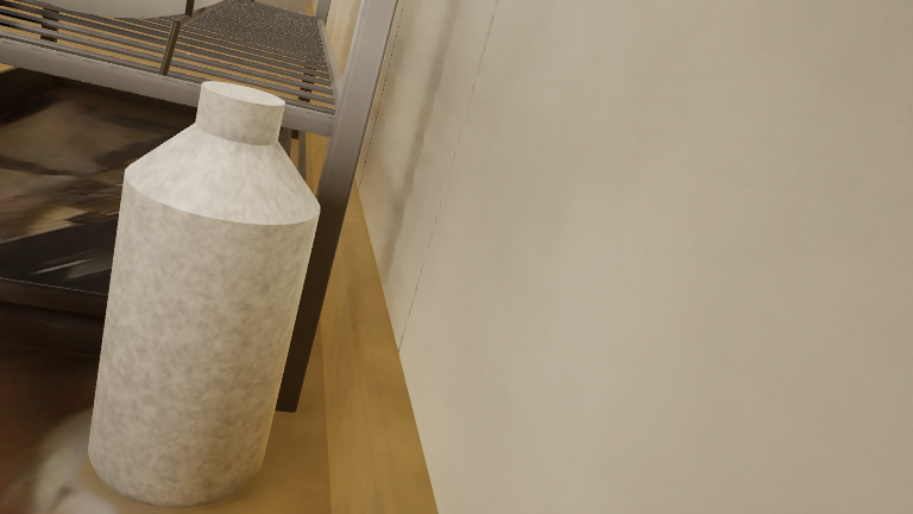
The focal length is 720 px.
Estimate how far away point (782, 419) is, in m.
0.079
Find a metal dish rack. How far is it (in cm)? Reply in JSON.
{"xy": [153, 82], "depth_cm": 24.4}
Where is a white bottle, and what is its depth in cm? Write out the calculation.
Pixel: (232, 300)
Opposite edges: (156, 506), (232, 142)
Apparent size = sqrt((232 - 156)**2 + (506 - 142)**2) = 372 px
True size ~ 11.6 cm
Depth = focal length * true size / apparent size = 720 * 11.6 / 372 = 22.5 cm
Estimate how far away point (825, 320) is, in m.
0.075
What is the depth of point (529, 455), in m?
0.138
